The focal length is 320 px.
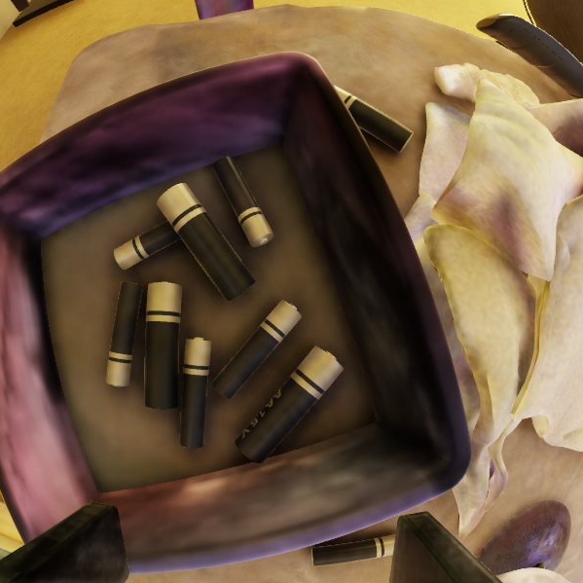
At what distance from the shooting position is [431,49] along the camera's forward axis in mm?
177

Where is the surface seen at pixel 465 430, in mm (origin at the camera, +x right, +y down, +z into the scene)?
(54, 41, 81)

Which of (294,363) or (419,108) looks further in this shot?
(419,108)

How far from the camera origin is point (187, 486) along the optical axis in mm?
109

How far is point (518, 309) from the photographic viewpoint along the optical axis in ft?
0.30

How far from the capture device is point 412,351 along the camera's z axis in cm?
9.4

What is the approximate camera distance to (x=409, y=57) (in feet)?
0.57

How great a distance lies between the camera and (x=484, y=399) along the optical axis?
86mm

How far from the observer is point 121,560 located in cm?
4.6

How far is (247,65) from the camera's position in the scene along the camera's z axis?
0.341 ft

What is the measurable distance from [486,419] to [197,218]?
0.12 metres

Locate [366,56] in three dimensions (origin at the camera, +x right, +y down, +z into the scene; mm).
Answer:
(50, -156, 170)

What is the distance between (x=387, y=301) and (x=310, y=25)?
0.684 ft

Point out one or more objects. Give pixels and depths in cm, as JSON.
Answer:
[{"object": "large battery", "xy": [307, 394], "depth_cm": 11.1}, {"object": "small battery", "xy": [191, 395], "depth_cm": 11.3}]

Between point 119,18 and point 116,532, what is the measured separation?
174.2cm

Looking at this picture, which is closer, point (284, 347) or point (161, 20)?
point (284, 347)

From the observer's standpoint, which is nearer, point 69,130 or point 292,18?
point 69,130

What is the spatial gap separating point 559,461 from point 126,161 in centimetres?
28.4
